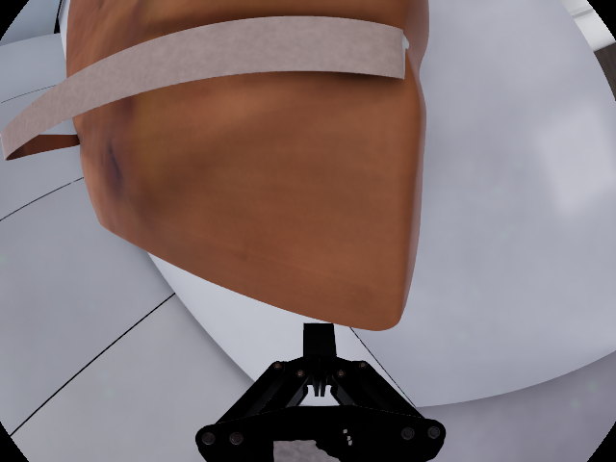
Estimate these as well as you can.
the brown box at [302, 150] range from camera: 61 mm
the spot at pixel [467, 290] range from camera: 210 mm
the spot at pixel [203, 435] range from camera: 61 mm
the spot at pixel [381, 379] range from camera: 88 mm
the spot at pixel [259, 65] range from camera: 38 mm
